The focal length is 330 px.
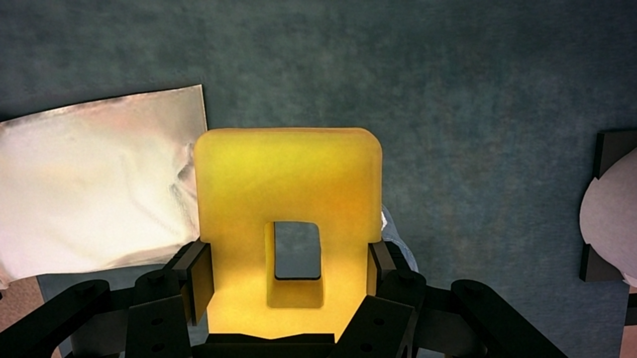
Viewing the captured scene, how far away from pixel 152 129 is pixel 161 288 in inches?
10.63

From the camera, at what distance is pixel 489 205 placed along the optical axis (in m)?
0.371

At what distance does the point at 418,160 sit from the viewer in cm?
35.9

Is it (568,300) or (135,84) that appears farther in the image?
(568,300)

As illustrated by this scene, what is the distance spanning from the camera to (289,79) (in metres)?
0.339

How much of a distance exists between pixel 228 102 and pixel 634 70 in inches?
16.39

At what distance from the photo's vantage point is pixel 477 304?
3.56 inches

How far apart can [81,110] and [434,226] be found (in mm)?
387

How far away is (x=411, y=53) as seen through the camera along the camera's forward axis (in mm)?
333

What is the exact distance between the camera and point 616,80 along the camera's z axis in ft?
1.114

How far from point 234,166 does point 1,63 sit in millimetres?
375

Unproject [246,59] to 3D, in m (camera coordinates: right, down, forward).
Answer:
(-0.073, -0.120, 0.334)

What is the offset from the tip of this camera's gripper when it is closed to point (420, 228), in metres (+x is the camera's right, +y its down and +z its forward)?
(0.128, 0.024, 0.229)

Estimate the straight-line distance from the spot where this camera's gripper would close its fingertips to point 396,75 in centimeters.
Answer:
25.2

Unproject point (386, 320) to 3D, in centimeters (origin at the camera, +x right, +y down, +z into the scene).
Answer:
(1.6, 3.3, 7.6)

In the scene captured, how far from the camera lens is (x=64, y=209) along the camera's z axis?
319 millimetres

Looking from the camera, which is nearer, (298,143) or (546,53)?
(298,143)

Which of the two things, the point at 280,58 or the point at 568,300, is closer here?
the point at 280,58

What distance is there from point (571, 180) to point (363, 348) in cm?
40.0

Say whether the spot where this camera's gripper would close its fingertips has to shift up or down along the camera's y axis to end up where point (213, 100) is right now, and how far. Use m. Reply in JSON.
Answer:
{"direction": "up", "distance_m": 0.113}

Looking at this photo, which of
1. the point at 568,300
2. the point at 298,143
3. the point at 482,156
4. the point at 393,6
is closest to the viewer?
the point at 298,143

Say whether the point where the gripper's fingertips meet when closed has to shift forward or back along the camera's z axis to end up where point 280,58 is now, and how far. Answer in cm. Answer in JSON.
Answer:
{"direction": "forward", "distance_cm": 18.7}

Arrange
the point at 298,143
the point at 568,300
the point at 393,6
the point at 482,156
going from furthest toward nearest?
the point at 568,300
the point at 482,156
the point at 393,6
the point at 298,143

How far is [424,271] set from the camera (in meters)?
0.390

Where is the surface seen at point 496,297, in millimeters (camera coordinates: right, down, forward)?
(50, 33, 94)

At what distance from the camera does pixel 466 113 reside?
13.67 inches

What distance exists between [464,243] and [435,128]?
0.456ft
